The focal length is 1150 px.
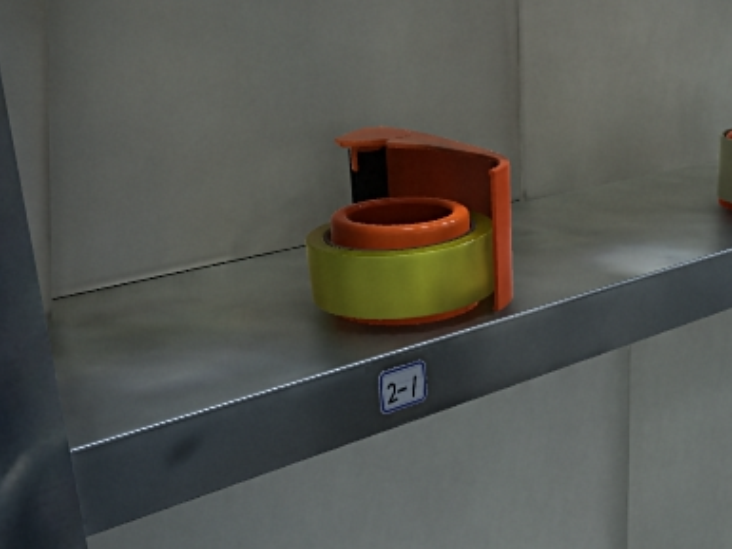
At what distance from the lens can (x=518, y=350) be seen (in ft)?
1.91

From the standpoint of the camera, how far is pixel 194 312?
0.62m

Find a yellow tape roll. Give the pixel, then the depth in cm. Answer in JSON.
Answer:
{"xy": [464, 259], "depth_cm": 56.2}

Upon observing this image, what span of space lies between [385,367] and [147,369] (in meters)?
0.11

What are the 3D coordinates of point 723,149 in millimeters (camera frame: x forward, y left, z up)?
(769, -241, 85)

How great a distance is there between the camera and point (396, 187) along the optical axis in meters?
0.70

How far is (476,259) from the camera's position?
0.57 meters

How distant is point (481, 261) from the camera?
1.877ft

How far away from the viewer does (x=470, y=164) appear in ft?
2.07

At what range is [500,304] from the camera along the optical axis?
582 millimetres

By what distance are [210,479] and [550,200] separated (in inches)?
16.78

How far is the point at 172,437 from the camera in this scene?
473 millimetres

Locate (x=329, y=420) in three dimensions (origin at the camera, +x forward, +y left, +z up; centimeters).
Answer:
(51.9, 1.6, -6.6)
